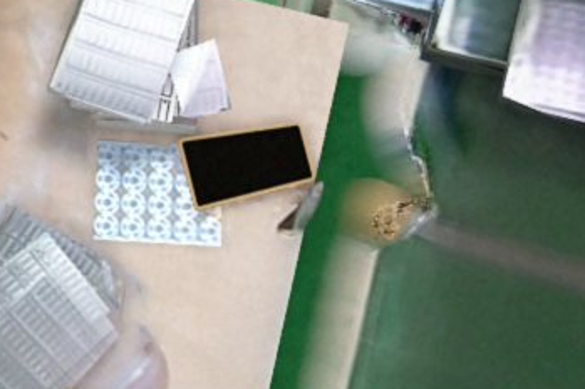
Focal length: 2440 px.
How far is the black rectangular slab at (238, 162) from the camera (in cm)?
304.0
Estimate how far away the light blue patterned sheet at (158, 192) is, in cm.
306.2
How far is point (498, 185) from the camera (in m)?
3.130
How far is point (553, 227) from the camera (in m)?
3.136
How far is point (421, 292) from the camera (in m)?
3.091
